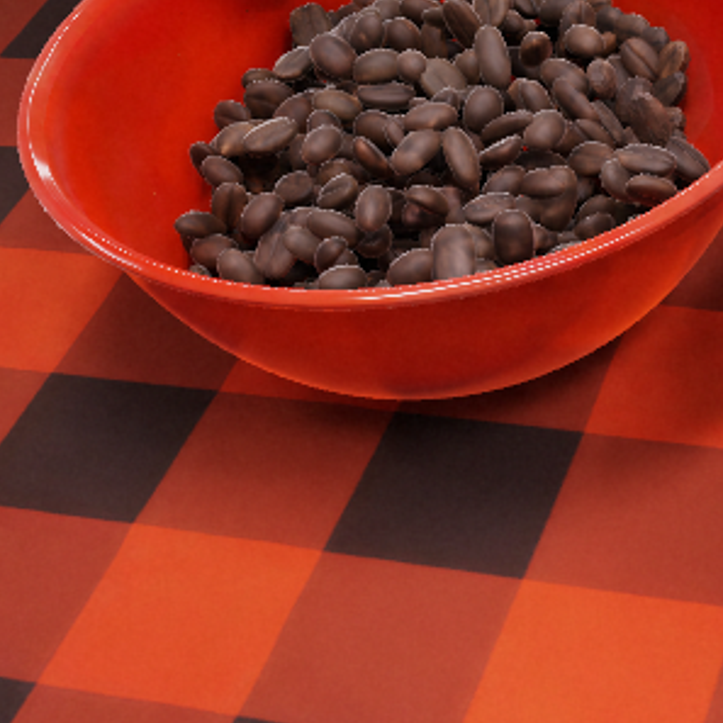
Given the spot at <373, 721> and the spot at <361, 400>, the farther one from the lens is the spot at <361, 400>.
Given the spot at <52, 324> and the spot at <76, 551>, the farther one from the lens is the spot at <52, 324>.
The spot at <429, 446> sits 35.3 cm from the camera.
